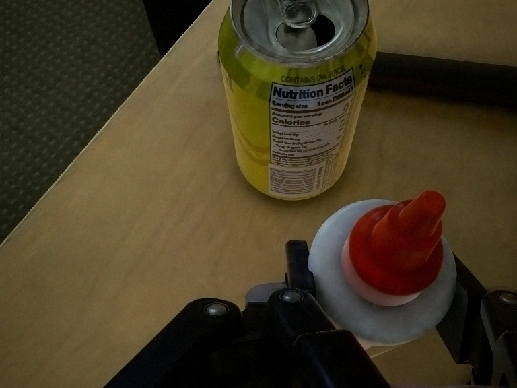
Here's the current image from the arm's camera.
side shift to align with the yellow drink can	1.5 centimetres to the left
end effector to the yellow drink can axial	3.4 centimetres
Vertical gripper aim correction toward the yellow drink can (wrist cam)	up
